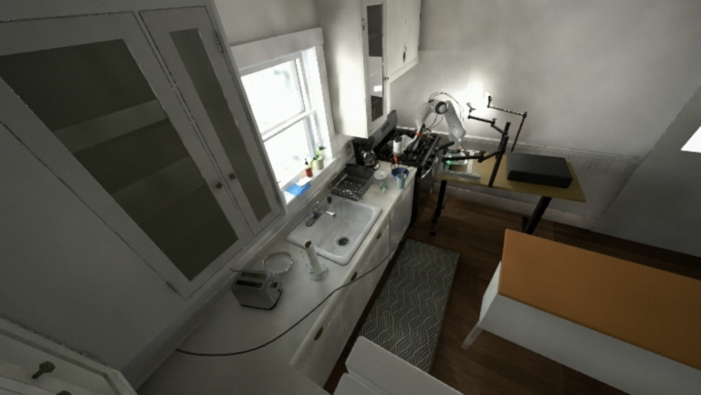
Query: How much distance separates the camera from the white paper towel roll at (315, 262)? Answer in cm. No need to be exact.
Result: 149
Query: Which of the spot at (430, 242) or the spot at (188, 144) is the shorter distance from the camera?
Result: spot at (188, 144)
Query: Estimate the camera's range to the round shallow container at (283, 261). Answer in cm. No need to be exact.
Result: 169
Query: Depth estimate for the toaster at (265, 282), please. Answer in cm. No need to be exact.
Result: 136
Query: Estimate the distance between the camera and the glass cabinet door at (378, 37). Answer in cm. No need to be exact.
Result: 174
